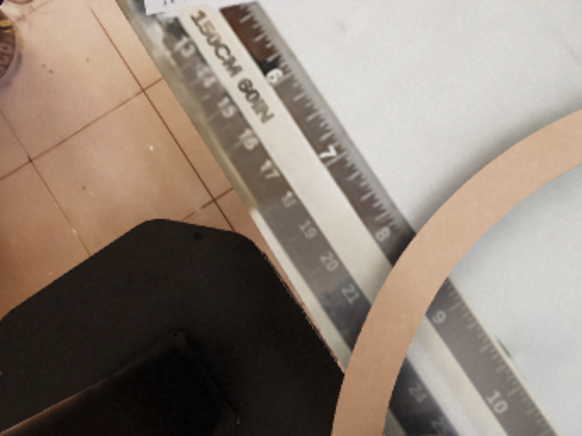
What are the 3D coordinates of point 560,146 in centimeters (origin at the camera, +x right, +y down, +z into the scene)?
(6.4, -1.5, 9.6)

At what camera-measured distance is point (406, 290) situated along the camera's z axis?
9.3 cm

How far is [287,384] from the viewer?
0.605m

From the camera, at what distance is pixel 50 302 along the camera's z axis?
0.636 m

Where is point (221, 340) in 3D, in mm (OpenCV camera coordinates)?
(-106, 203, 619)

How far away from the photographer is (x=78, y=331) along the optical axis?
2.058ft

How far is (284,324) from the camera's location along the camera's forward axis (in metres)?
0.621

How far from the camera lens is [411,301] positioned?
0.092 m

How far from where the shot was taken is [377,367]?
0.296ft

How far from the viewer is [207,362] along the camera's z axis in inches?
24.17

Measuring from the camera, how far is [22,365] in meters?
0.620

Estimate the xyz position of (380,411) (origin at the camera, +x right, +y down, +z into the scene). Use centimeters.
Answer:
(2.1, 4.6, 8.9)
